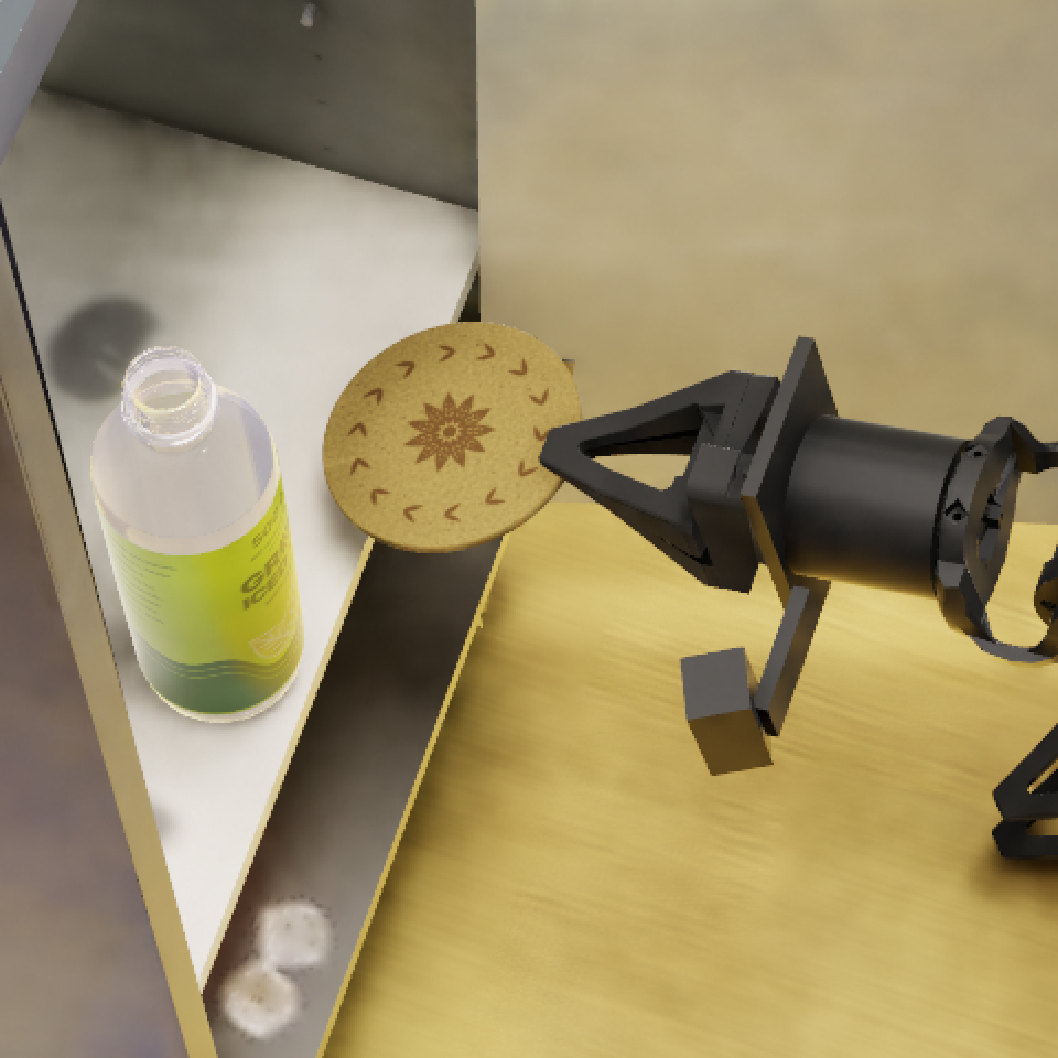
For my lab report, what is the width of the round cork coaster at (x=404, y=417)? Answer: 98 mm
